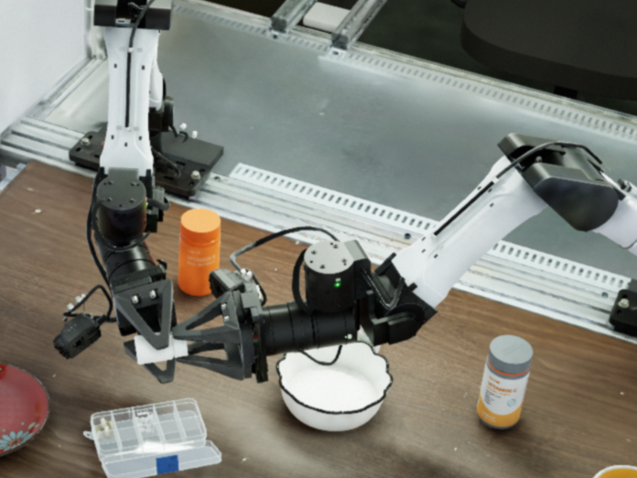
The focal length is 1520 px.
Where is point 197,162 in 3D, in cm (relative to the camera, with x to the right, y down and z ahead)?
(-17.5, -11.0, 219.1)

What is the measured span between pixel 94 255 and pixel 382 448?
41.8 cm

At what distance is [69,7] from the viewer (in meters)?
2.322

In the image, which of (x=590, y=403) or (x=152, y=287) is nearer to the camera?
(x=152, y=287)

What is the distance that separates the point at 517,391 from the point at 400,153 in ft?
1.918

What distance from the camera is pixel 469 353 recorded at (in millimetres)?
1942

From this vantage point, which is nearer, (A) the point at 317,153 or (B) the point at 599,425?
(B) the point at 599,425

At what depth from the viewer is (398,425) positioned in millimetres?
1828

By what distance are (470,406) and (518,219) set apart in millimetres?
274

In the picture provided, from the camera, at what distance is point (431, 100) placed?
240.7 cm

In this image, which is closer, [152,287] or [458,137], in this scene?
[152,287]

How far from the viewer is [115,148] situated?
5.998ft

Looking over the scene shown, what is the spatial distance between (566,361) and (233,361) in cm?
46.9

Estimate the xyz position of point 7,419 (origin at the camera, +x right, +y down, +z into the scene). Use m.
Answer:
(-0.363, 0.211, 1.771)

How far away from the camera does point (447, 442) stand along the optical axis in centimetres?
181.1

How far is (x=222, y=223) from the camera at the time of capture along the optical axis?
2114mm

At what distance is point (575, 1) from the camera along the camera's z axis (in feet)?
10.772

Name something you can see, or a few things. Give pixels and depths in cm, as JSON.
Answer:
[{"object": "clear plastic pill organizer", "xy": [148, 452], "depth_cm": 174.1}, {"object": "small white pill bottle", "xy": [151, 353], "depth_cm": 170.0}, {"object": "orange bottle", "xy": [194, 255], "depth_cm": 194.3}]
